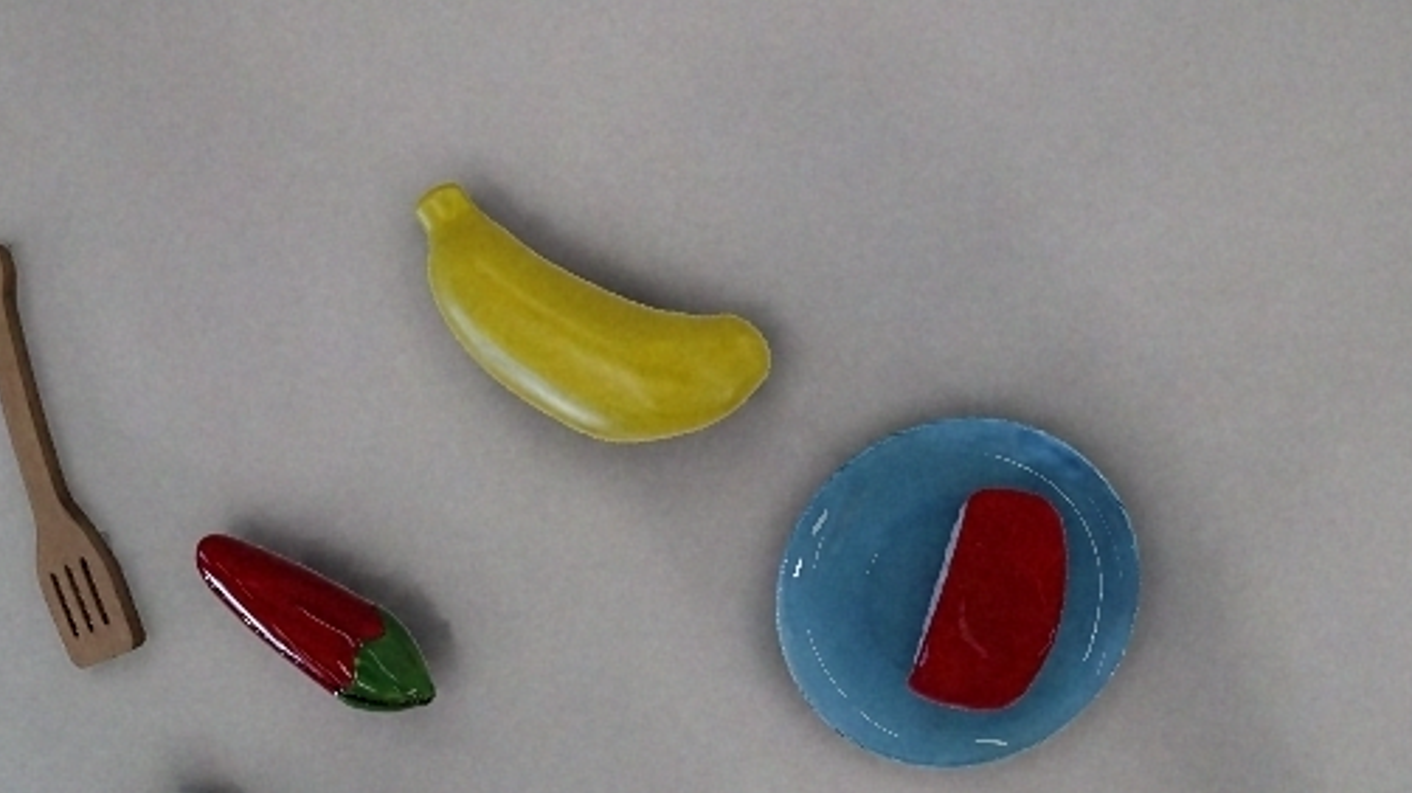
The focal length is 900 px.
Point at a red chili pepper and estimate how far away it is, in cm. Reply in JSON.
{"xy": [347, 631], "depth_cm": 19.7}
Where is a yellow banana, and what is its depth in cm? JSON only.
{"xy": [639, 355], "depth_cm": 19.2}
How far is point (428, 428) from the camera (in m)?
0.22
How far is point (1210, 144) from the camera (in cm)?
22.5
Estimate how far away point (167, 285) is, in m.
0.22
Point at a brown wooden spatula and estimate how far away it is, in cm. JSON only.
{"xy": [97, 603], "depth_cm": 21.5}
